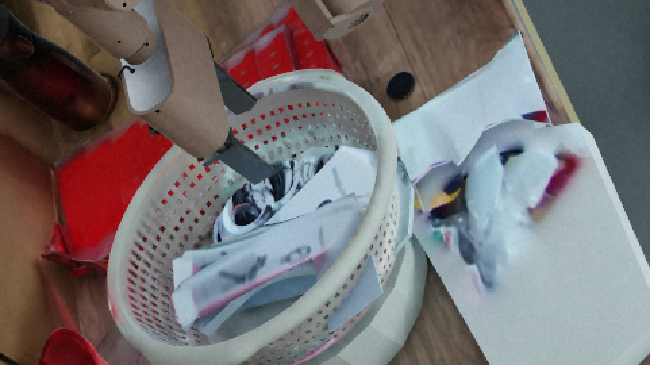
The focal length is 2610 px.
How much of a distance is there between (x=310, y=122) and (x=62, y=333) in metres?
0.330

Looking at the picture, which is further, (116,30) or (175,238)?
(175,238)

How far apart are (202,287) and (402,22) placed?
37.5cm

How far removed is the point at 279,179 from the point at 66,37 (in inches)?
17.50

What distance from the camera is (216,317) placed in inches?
100.64

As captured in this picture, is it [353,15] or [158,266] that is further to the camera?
[158,266]

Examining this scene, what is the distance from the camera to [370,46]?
274.5 cm

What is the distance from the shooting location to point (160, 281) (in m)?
2.654

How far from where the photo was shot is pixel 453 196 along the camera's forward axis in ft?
8.409

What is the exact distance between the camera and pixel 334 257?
2.495 meters

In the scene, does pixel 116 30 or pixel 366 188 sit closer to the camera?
pixel 116 30

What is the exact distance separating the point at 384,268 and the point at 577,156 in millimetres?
214

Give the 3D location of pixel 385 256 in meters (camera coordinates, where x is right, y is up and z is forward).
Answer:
(0.058, -0.070, 2.500)

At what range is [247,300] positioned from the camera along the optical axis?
261.6 centimetres

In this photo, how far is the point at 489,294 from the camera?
8.145 feet

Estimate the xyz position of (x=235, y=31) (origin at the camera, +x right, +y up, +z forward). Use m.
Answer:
(-0.098, 0.165, 2.866)

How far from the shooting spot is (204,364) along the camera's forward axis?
2.446 metres
